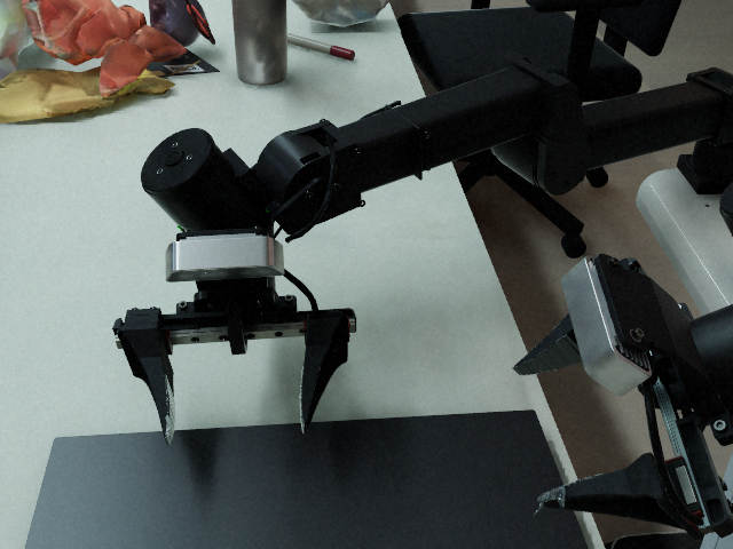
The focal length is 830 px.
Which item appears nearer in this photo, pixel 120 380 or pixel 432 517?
pixel 432 517

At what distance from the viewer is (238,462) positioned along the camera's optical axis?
58.3cm

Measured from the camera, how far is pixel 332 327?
57.4 cm

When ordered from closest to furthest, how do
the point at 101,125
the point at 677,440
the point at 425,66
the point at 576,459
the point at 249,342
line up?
the point at 677,440, the point at 249,342, the point at 101,125, the point at 576,459, the point at 425,66

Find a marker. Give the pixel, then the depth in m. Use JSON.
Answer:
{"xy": [305, 42], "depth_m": 1.261}

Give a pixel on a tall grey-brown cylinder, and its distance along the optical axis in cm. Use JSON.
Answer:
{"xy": [253, 22], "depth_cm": 109.7}

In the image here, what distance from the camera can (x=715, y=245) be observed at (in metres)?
0.868

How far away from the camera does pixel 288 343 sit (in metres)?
0.724

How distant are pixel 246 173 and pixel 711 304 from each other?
0.484m

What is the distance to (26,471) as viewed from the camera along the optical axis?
0.603 meters

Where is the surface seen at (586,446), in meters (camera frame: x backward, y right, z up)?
(-1.628, 0.433, -0.338)

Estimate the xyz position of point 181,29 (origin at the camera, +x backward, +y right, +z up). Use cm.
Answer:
(-117.9, -26.3, 34.9)

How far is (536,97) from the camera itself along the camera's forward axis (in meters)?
0.719

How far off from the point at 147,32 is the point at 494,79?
2.034 feet

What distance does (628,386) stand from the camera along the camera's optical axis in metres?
0.399

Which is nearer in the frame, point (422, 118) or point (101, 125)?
point (422, 118)

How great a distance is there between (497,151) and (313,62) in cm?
51.5

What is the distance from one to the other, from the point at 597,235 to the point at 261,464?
1813mm

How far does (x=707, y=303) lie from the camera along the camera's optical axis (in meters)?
0.822
